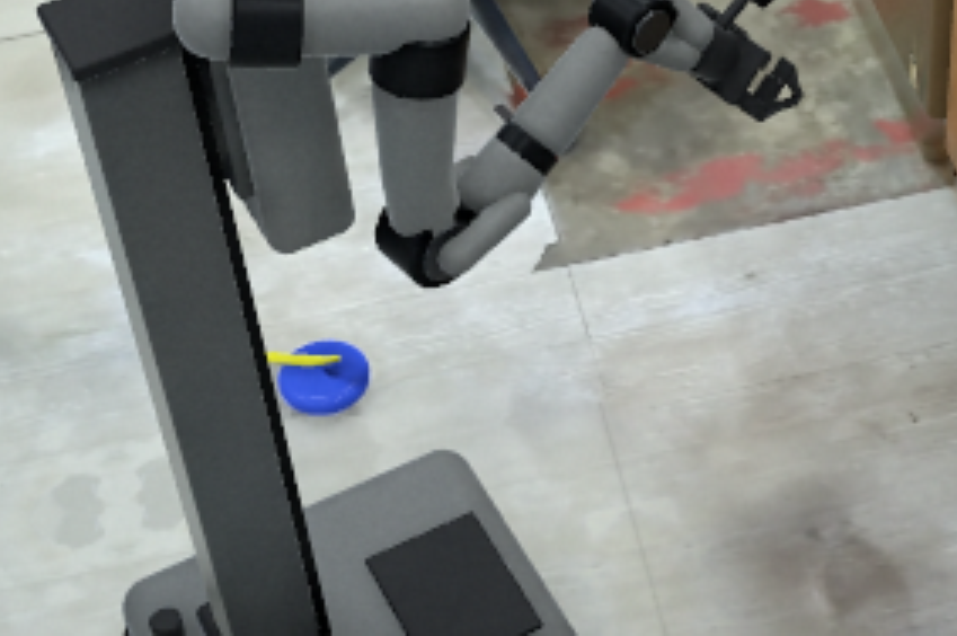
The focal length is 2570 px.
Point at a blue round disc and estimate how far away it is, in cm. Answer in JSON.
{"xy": [322, 383], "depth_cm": 359.2}
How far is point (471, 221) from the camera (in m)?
2.425
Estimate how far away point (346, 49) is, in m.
2.253
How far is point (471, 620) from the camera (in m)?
3.085
